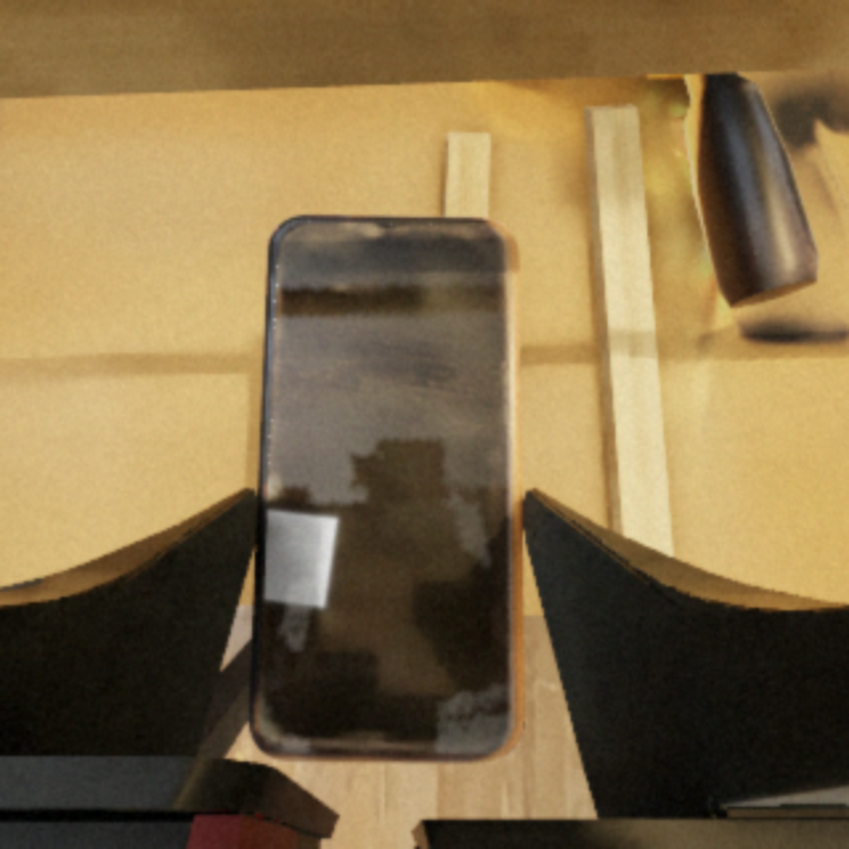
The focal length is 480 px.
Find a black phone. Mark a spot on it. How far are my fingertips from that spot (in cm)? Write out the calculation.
Where the fingertips would meet: pixel (389, 485), depth ≈ 14.5 cm
Black phone: pixel (407, 521), depth ≈ 14.7 cm
Forward = object depth − fingertip depth = 14.7 − 14.5 = 0.2 cm
Right of the fingertips ≈ 0.5 cm
Down from the fingertips ≈ 1.2 cm
Straight-line distance = √(forward² + right² + down²) = √(0.2² + 0.5² + 1.2²) = 1.3 cm
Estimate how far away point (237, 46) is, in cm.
8.6
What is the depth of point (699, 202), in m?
0.209
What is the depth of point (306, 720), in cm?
14.1
